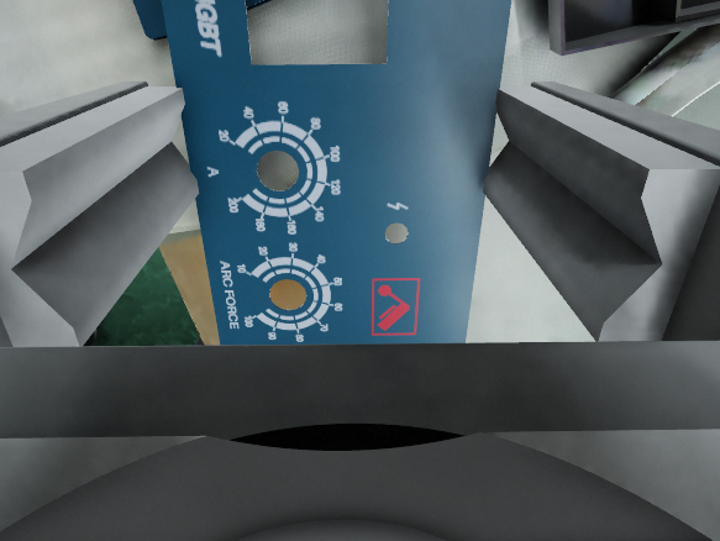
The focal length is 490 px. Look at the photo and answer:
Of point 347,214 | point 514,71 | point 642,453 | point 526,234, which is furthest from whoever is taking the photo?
point 514,71

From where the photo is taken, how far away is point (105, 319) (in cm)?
104.5

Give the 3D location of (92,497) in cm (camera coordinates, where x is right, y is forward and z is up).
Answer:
(-1.0, 1.8, -0.8)

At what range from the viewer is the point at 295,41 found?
0.434 ft

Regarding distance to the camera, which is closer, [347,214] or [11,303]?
[11,303]

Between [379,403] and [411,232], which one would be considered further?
[411,232]

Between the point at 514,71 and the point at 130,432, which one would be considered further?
the point at 514,71

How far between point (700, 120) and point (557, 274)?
131 mm

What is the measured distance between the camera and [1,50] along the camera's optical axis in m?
0.136

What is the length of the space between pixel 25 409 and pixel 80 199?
0.052 meters

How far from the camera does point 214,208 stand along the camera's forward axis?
0.344 feet

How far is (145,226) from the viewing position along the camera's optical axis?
7.7 cm

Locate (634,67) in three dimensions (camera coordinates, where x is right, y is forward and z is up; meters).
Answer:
(0.077, 0.139, 0.057)

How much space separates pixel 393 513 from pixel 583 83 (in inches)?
5.82

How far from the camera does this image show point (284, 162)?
0.149 metres

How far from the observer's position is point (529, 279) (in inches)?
7.16

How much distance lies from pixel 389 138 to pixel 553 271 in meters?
0.045

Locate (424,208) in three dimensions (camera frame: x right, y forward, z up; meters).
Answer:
(0.014, 0.106, 0.014)

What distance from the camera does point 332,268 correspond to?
11.3cm

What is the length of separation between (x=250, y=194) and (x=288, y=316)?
32 millimetres

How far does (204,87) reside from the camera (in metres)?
0.093

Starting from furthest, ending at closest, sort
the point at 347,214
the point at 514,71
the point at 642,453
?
the point at 514,71 > the point at 347,214 > the point at 642,453

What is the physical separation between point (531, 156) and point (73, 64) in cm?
12.7
